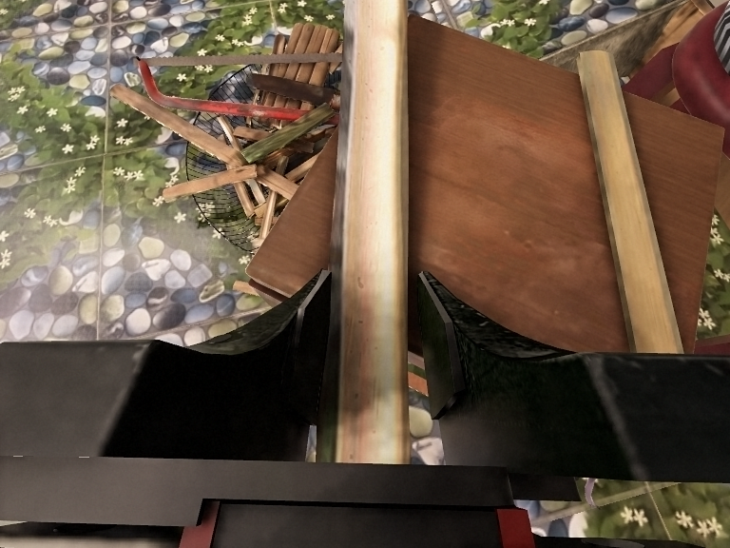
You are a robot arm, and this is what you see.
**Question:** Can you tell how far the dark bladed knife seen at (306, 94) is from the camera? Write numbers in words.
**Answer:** Sixty centimetres.

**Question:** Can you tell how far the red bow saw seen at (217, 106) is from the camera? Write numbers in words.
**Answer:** Fifty-eight centimetres.

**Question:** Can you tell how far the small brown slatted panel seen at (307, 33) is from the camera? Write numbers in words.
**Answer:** Sixty-three centimetres.

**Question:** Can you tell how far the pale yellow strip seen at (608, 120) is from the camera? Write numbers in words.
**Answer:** Eighteen centimetres.

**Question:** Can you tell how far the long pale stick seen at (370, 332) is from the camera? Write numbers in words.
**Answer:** Fifteen centimetres.

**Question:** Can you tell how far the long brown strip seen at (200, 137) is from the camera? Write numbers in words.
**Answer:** Fifty-six centimetres.

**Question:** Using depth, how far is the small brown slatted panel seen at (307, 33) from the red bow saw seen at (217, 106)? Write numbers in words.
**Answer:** Twenty-five centimetres.

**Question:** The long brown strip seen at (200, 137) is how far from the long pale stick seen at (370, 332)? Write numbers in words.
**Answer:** Fifty-nine centimetres.

